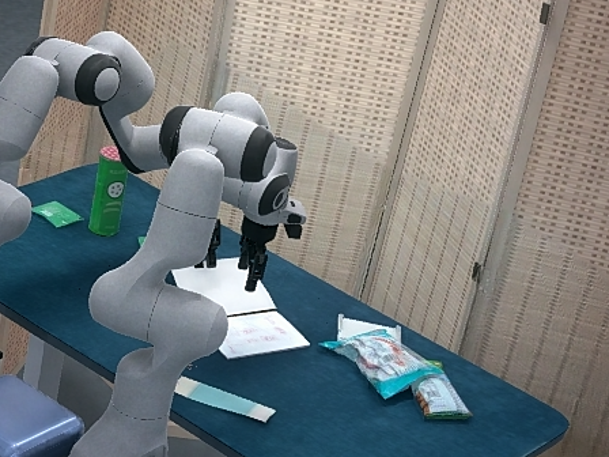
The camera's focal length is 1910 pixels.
Please compute the straight-line distance between the surface at (x=337, y=162) and the green packet @ (x=59, y=215). Use m. No need to be exact.
0.7 meters
Please report the distance between the lens and the light blue bookmark @ (x=210, y=399). Use m. No need to be exact.
3.8 meters
How far off is the surface at (x=234, y=423) from whoever took this picture? Use m. No need to be exact.
3.8 meters
Estimate the distance between the camera and the green can @ (x=108, y=199). Use m. No need to be exact.
4.3 meters
Length of the straight line joining the green can @ (x=108, y=199) and the surface at (x=487, y=305)? Use m. No need to be exact.
0.9 meters
What's the distance between the light blue bookmark @ (x=210, y=399) and the surface at (x=105, y=177)? Use m. No need to be exact.
0.7 meters
